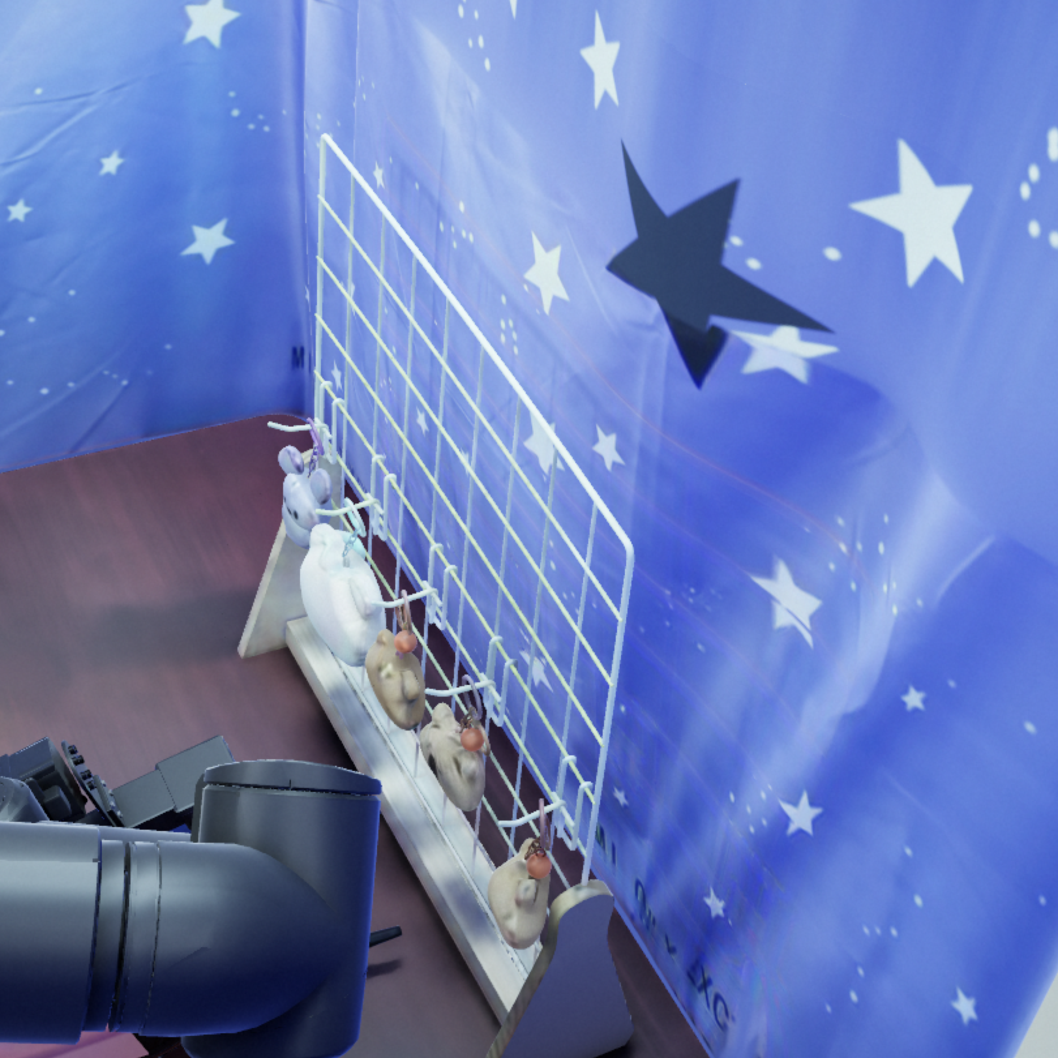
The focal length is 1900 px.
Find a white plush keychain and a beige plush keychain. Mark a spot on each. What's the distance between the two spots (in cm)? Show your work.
White plush keychain: pixel (352, 630), depth ≈ 134.2 cm
Beige plush keychain: pixel (462, 780), depth ≈ 124.0 cm
Difference across the image ≈ 12.5 cm
Depth difference = 134.2 - 124.0 = 10.2 cm
Distance = √(difference across the image² + depth difference²) = √(12.5² + 10.2²) = 16.1 cm
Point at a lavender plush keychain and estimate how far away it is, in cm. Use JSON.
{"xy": [299, 515], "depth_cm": 142.3}
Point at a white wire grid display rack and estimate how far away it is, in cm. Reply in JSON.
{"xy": [583, 1002], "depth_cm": 124.8}
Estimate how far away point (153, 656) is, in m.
1.55
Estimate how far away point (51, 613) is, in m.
1.57
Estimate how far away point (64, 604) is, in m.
1.58
